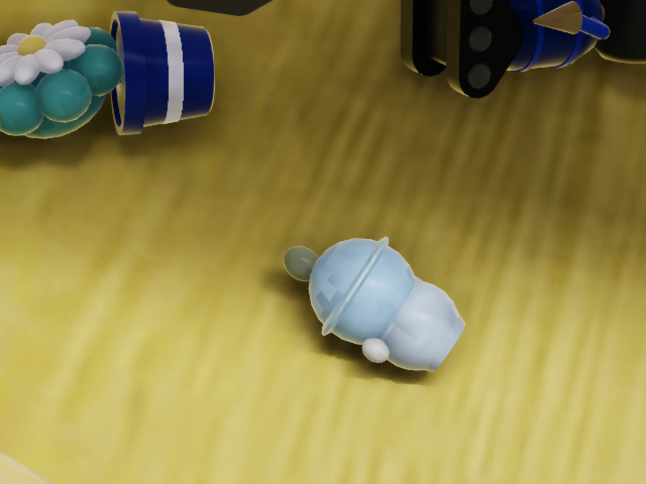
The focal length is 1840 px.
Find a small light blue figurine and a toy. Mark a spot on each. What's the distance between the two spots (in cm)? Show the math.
Small light blue figurine: at (379, 285), depth ≈ 34.9 cm
Toy: at (72, 83), depth ≈ 35.5 cm
Offset across the image ≈ 7.1 cm
Depth offset = 35.5 − 34.9 = 0.6 cm
Total distance = √(offset across the image² + depth offset²) = √(7.1² + 0.6²) = 7.1 cm
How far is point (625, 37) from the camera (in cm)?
39.9
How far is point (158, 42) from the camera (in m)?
0.364
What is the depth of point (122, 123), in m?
0.366
